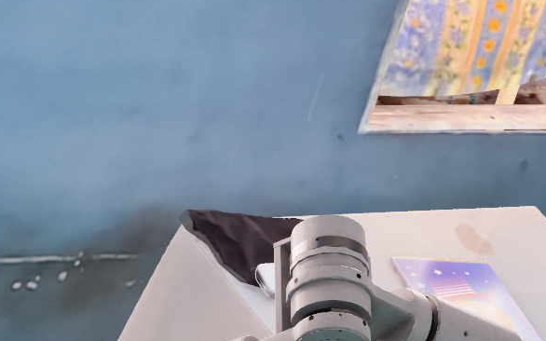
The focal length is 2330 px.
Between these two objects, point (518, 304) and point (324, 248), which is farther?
point (518, 304)

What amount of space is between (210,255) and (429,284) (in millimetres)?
334

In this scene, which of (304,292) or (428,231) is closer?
(304,292)

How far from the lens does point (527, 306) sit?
3.443 m

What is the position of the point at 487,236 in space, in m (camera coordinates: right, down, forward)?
(0.332, 0.101, 3.601)

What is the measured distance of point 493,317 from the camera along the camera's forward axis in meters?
3.373

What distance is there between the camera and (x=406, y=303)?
259.9 cm

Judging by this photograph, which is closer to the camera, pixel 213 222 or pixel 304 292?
pixel 304 292

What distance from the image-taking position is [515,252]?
140.99 inches

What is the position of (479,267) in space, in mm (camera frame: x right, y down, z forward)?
(309, 146, 3490)

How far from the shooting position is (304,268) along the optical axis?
256.2 centimetres

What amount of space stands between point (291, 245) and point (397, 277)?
0.817 m

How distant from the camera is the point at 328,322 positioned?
2506 millimetres

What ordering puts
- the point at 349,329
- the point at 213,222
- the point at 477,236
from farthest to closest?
1. the point at 477,236
2. the point at 213,222
3. the point at 349,329

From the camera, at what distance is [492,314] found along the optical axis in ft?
11.088

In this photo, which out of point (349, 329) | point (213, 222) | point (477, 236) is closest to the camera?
point (349, 329)

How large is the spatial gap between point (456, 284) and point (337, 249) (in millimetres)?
890

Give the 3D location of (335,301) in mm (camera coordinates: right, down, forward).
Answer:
(68, 142, 2524)

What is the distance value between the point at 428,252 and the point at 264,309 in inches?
14.74

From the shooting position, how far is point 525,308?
343.6 cm

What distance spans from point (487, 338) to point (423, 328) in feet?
0.298

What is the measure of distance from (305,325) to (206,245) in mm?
833

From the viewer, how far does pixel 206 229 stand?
3.347 metres
